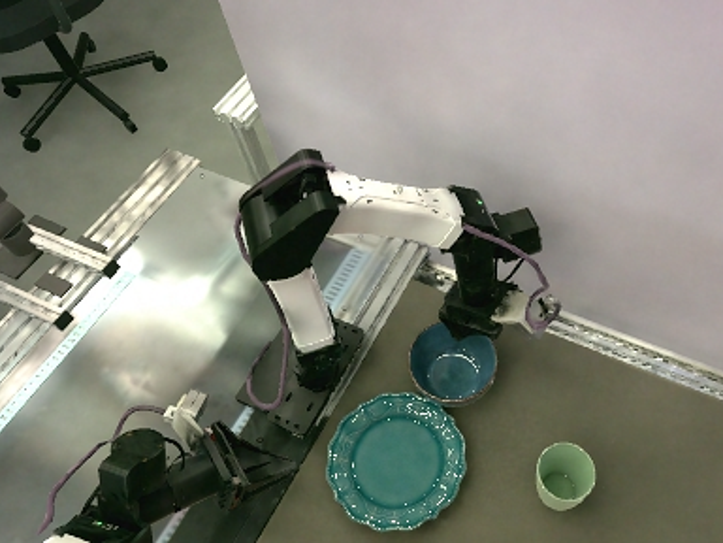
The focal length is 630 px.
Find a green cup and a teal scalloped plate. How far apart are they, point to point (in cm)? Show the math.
Green cup: at (562, 462), depth ≈ 91.4 cm
Teal scalloped plate: at (422, 459), depth ≈ 94.9 cm
Difference in the image plane ≈ 20.5 cm
Depth difference = 94.9 - 91.4 = 3.5 cm
Total distance = √(difference in the image plane² + depth difference²) = √(20.5² + 3.5²) = 20.8 cm
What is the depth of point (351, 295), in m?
1.119
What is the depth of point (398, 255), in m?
1.173
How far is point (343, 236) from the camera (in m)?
1.191
